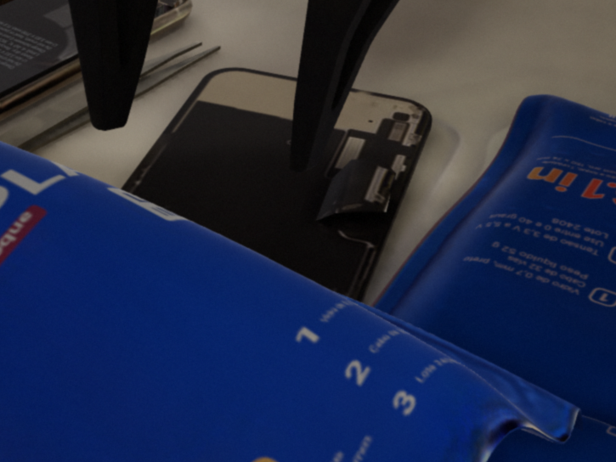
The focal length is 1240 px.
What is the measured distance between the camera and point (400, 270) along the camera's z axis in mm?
304

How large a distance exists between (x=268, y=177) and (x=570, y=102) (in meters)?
0.093

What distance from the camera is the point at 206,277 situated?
18.9 cm

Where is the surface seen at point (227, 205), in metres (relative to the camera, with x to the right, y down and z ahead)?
(-0.022, -0.007, 0.330)

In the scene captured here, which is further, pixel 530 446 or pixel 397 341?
pixel 530 446

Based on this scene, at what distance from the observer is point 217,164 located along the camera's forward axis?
13.64 inches

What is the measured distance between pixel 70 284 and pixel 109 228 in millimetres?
12

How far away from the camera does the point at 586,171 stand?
0.327 m

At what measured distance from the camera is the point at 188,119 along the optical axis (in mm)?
365

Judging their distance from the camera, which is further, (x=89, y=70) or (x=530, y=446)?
(x=89, y=70)

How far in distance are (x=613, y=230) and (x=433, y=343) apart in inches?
4.24

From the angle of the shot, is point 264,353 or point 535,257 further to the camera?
point 535,257

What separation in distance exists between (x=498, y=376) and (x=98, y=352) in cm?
6.9

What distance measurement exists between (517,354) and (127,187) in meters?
0.123

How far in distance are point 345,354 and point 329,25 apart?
0.305 ft

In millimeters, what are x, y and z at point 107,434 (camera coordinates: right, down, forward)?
(-28, 28, 170)

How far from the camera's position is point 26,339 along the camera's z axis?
0.588ft

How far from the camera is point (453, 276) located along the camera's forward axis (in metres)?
0.287

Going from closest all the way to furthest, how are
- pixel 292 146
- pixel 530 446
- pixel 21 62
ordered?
pixel 530 446 → pixel 292 146 → pixel 21 62

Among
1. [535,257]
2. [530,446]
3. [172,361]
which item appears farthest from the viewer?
[535,257]

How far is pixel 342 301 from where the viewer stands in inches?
7.69

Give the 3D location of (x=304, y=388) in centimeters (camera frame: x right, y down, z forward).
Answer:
(0.0, 2.3, 17.9)

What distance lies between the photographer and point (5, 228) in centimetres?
18.9
